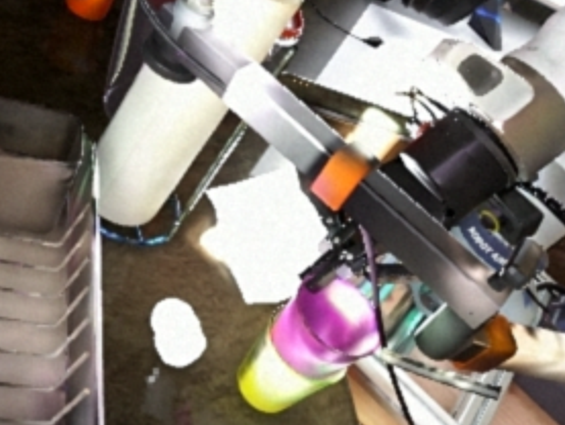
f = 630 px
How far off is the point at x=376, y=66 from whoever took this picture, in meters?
1.219 m
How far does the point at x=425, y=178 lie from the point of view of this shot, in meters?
0.518 m
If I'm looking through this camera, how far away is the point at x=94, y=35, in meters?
0.842 m
